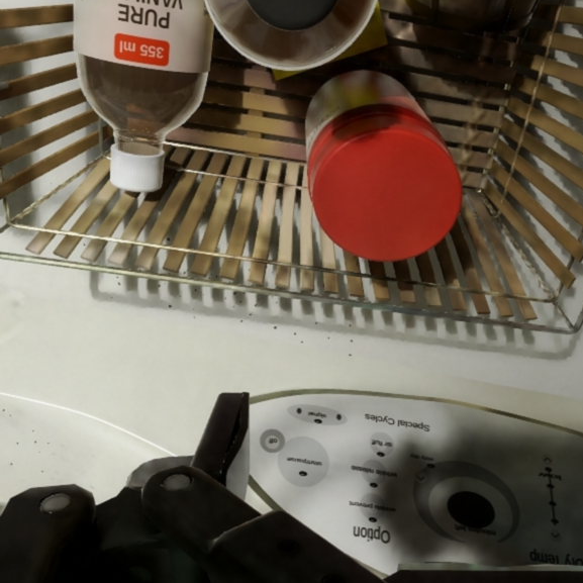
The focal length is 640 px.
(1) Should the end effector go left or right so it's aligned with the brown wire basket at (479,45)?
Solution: Pretty sure it's right.
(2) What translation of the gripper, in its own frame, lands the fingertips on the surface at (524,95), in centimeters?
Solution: It's 9.6 cm right, 8.3 cm up and 25.7 cm forward.
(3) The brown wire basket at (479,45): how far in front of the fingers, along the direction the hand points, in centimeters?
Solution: Looks like 24.1 cm.
